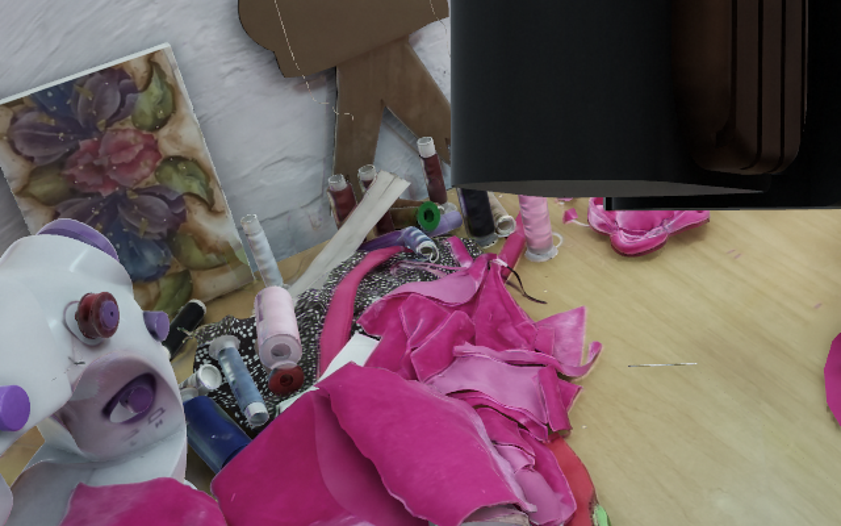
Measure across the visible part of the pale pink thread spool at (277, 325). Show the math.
True size: about 2.4 cm
Endpoints: (256, 330), (296, 322)
Size in the image = sqrt((296 - 256)^2 + (330 - 322)^2) = 41 px
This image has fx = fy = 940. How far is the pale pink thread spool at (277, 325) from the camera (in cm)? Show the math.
Distance = focal length * true size / size in the image = 940 * 2.4 / 41 = 55.0 cm
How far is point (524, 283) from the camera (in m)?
0.62
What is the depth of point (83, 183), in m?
0.64
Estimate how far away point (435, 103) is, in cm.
73.1
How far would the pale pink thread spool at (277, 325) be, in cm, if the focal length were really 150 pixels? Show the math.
Distance = focal length * true size / size in the image = 150 * 2.4 / 41 = 8.8 cm
